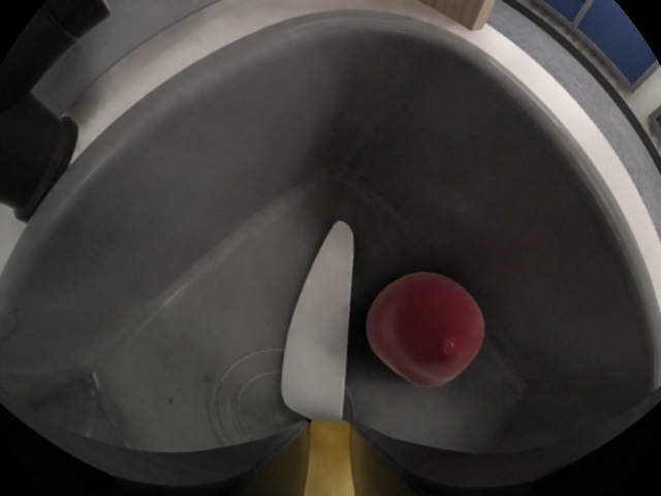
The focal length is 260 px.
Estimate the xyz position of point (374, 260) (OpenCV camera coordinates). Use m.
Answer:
(0.018, 0.005, 0.103)

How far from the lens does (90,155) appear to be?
0.126 feet

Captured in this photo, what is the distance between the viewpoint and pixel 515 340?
8.2 centimetres

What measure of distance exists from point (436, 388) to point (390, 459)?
72 mm

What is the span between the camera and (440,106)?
62 mm

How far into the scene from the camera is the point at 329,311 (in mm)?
93

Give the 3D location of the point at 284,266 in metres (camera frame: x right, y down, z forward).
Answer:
(-0.018, 0.007, 0.103)

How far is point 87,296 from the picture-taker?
0.06 m

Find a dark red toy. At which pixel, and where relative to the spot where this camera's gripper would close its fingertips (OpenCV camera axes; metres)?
(418, 326), offset (0.023, -0.047, -0.017)

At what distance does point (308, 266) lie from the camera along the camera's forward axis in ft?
0.34

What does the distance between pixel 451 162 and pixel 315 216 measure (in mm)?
58

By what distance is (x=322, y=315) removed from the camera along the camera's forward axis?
93 mm

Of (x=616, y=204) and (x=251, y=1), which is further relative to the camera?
(x=251, y=1)

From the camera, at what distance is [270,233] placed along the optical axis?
10.6cm

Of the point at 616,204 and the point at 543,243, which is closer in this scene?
the point at 616,204

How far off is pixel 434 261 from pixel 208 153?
91mm

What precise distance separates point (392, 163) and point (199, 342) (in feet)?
0.34

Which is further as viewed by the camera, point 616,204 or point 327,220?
point 327,220
